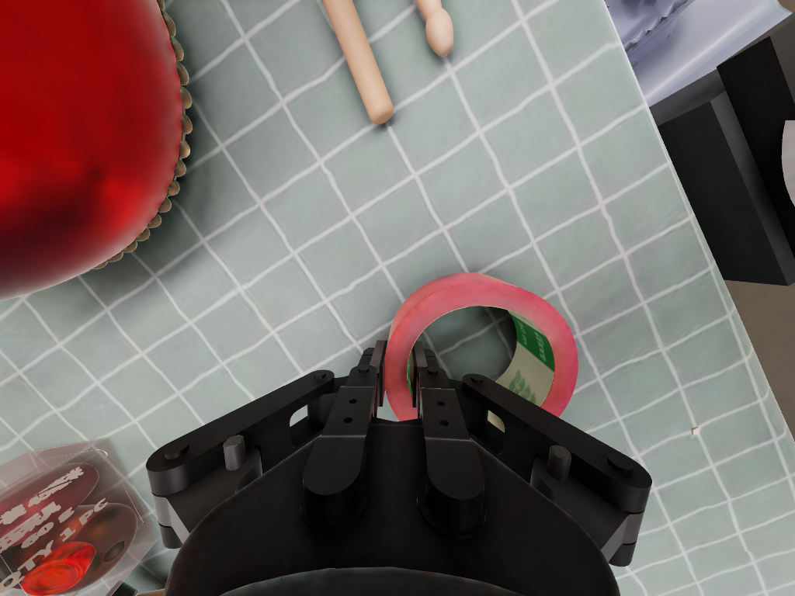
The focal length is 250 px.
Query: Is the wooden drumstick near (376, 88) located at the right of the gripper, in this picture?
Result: No.
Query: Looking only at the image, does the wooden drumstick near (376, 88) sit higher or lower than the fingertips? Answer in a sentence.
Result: The wooden drumstick near (376, 88) is higher in the image.
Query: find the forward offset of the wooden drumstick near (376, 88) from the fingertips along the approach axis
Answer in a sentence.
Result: The gripper's remaining advance to be level with the wooden drumstick near (376, 88) is 1.9 cm.
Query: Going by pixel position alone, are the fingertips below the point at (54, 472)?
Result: No.
